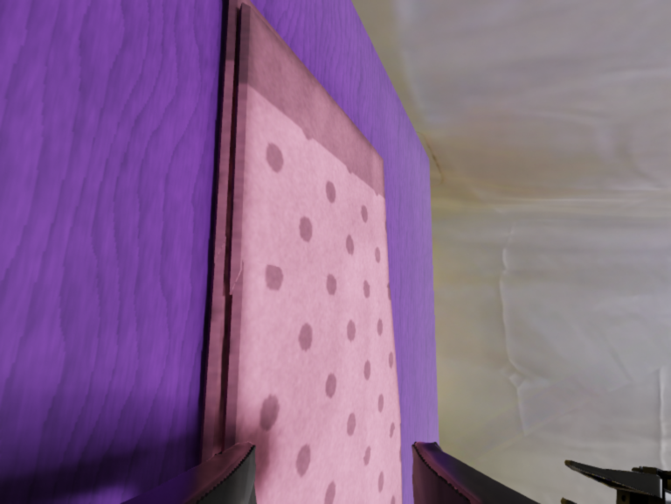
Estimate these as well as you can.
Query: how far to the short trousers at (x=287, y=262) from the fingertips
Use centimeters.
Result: 6 centimeters
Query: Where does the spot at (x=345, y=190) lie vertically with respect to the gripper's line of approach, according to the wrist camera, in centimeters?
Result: 7 centimeters up
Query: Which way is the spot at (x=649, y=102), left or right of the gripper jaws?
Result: right
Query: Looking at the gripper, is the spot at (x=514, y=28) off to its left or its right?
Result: right
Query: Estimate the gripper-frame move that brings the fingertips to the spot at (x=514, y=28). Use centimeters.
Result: 12 centimeters right; 18 centimeters up; 16 centimeters forward
